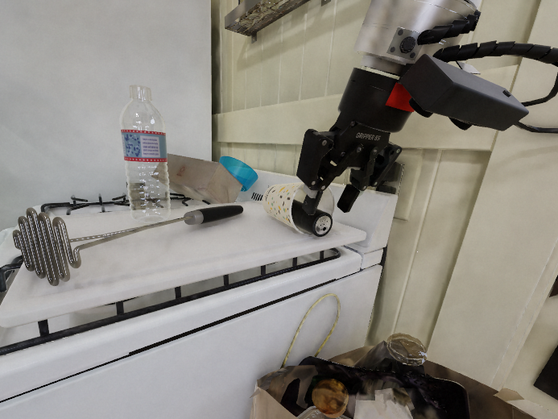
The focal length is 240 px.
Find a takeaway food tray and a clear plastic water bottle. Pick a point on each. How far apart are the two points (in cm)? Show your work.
Takeaway food tray: pixel (454, 396), depth ≈ 30.1 cm
Clear plastic water bottle: pixel (146, 204), depth ≈ 37.3 cm
Offset across the image ≈ 48.3 cm
Depth offset = 37.3 - 30.1 = 7.2 cm
Straight-line distance = sqrt(offset across the image^2 + depth offset^2) = sqrt(48.3^2 + 7.2^2) = 48.8 cm
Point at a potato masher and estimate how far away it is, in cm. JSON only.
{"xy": [39, 235], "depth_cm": 20.6}
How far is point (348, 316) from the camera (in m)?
0.439
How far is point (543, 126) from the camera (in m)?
0.287
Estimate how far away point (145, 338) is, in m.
0.236
